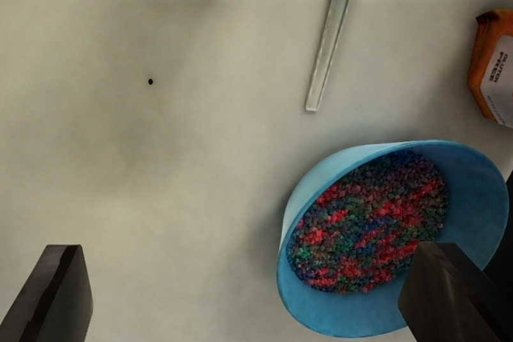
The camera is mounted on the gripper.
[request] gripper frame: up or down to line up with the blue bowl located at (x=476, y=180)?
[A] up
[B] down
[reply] B
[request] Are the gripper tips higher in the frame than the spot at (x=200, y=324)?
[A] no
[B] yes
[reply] B
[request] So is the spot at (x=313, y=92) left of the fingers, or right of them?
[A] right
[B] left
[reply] A
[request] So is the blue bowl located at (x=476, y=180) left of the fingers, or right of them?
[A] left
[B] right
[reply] B
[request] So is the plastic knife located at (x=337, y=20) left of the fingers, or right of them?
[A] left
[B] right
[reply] B
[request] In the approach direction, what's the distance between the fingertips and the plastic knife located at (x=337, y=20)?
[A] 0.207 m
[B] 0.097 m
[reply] A
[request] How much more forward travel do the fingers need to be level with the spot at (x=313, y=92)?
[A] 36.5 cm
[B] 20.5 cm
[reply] B
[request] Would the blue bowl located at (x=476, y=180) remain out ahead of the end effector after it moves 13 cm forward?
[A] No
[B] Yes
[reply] B
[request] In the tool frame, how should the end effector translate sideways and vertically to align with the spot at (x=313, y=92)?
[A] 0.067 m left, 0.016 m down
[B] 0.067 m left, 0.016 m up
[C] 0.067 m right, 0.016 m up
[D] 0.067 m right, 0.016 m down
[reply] D
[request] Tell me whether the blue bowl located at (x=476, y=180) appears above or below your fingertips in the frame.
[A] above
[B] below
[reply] A
